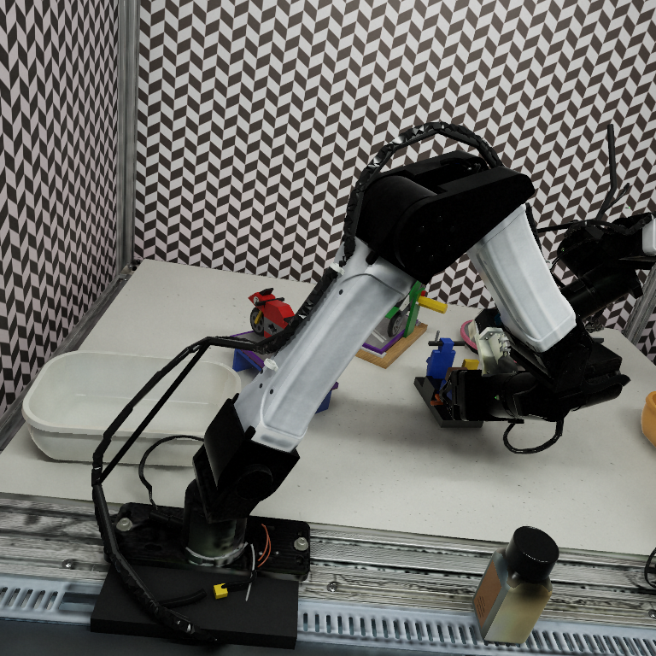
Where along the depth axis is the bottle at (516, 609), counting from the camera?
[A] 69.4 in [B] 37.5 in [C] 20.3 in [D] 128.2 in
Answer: [C] 20.3 in
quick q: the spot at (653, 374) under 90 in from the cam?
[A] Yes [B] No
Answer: [A] Yes
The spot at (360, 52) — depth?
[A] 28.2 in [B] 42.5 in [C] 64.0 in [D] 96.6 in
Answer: [B] 42.5 in
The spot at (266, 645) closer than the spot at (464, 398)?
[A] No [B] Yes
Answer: [B] Yes
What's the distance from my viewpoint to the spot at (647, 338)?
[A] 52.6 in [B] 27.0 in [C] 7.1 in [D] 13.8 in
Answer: [A] 52.6 in
